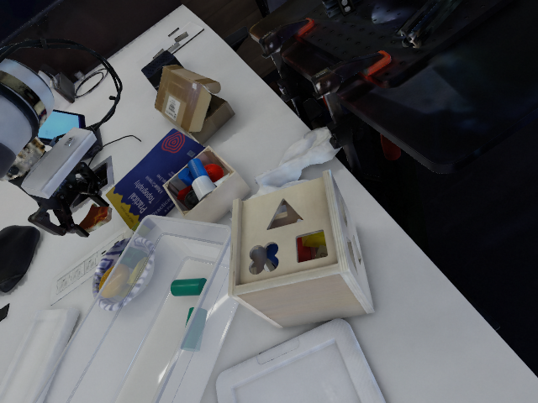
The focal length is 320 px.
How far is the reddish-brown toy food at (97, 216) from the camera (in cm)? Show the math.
True size ≈ 6.0 cm
Edge pixels: (88, 232), (104, 206)
Size in the image = sqrt((104 - 88)^2 + (232 - 206)^2) = 31 px
Depth = focal length * true size / size in the image = 320 * 6.0 / 31 = 61.9 cm
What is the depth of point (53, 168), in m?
0.492
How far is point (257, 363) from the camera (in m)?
0.437
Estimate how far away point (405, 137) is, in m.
0.372
